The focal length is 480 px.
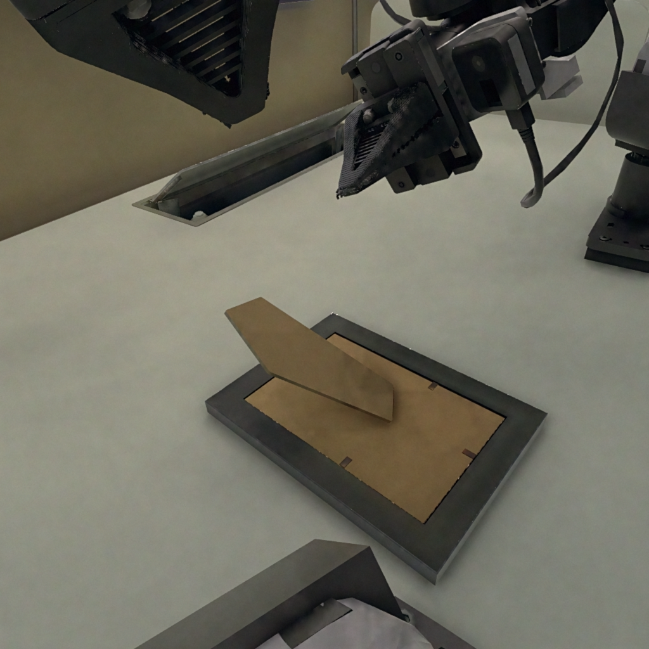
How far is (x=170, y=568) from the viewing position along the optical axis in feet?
0.876

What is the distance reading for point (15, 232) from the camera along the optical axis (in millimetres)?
654

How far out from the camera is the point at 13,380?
1.310 ft

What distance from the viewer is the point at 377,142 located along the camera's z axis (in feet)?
0.984

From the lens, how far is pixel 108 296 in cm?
49.9

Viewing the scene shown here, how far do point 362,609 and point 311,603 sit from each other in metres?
0.013

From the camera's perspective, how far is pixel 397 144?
296 millimetres

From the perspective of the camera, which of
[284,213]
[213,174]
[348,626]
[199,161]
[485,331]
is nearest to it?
[348,626]

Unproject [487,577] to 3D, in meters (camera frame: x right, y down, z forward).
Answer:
(0.086, 0.133, 0.255)

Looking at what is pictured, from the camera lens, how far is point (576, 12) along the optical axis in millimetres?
345

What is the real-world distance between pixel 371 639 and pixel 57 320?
0.487 m

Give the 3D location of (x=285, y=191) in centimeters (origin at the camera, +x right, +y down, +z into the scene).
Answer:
(-5.8, -19.8, 71.7)

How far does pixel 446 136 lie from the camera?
310mm

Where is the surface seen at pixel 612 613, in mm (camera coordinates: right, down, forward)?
(142, 142, 238)

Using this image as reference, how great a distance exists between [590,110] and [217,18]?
1.007 meters

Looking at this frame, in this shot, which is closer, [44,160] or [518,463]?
[518,463]

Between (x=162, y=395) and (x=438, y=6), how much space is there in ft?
1.143

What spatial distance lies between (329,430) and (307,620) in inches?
9.88

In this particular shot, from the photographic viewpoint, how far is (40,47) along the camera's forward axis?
611 mm

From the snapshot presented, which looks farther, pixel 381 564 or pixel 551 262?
pixel 551 262

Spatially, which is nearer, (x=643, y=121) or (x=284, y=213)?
(x=643, y=121)

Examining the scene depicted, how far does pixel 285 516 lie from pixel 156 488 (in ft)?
0.284

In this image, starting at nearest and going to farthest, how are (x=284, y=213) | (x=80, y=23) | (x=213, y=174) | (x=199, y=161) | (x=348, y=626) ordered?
(x=348, y=626)
(x=80, y=23)
(x=284, y=213)
(x=213, y=174)
(x=199, y=161)
